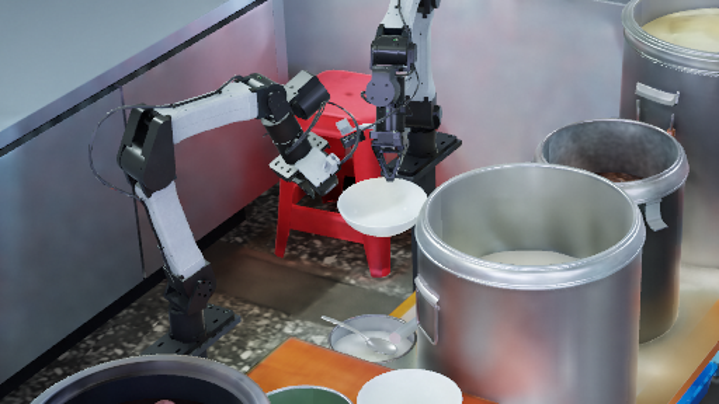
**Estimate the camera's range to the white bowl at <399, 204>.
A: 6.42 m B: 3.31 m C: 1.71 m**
B: 3.31 m

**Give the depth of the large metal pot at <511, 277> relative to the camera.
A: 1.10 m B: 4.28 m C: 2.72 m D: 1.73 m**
C: 2.72 m

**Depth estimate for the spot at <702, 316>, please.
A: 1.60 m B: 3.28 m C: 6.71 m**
B: 3.28 m

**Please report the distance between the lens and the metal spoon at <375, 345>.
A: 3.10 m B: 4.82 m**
A: 3.10 m

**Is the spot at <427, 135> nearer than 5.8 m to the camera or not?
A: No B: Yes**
B: Yes

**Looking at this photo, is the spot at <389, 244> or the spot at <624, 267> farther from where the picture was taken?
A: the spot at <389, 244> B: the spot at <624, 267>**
A: the spot at <389, 244>

